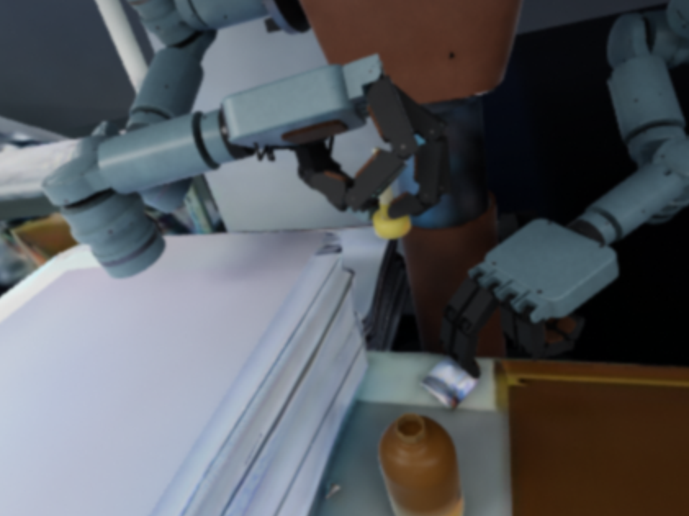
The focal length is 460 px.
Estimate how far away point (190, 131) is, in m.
0.347
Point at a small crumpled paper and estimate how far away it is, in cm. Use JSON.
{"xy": [450, 387], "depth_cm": 54.0}
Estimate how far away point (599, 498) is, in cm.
41.3
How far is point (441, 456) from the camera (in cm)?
37.9
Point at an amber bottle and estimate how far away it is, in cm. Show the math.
Location: (426, 505)
Opposite edges: (384, 481), (458, 468)
Span in the image = √((458 - 384)² + (481 - 468)²) = 75 px
Actual span ≈ 6.3 cm
Distance = focal length · actual span / span in the image = 460 · 6.3 / 75 = 38.6 cm
